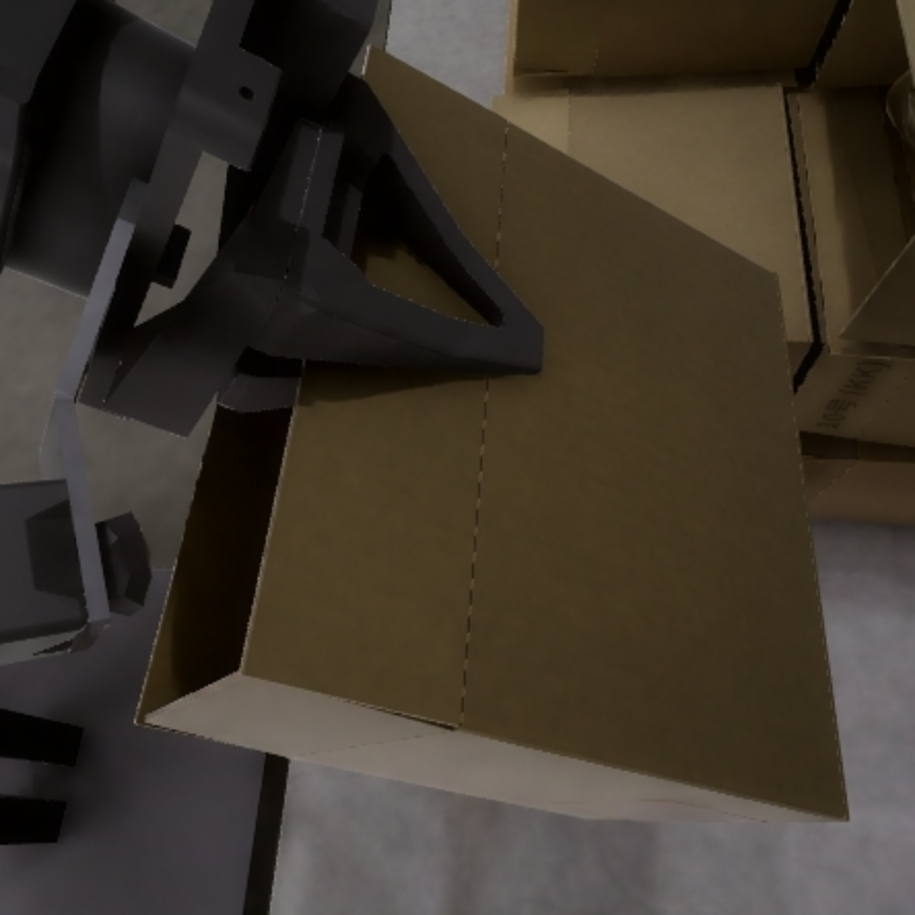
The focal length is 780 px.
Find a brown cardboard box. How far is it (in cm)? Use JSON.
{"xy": [472, 555], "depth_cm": 17.0}
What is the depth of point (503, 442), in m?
0.185
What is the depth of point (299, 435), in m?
0.161
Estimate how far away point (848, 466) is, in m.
0.453
